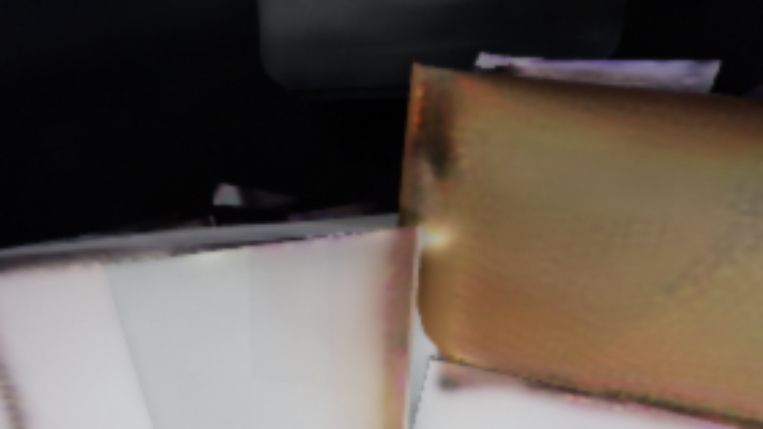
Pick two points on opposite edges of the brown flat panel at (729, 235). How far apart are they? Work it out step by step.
Real size ≈ 15.0 cm
Edge pixels: (712, 423), (742, 98)
Size in pixels = √((742 − 712)² + (423 − 98)²) = 326 px
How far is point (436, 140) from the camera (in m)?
0.20
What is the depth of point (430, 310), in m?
0.23
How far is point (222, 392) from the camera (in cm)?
25.5
